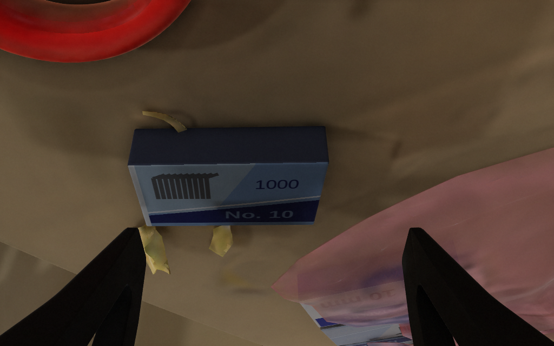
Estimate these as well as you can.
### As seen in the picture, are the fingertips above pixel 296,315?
Yes.

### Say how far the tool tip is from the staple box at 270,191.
1.5 centimetres.

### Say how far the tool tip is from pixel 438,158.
5.8 centimetres.

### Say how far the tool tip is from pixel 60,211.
8.5 centimetres.

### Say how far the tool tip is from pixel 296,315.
14.7 centimetres.

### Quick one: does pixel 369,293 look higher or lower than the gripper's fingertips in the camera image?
Lower.

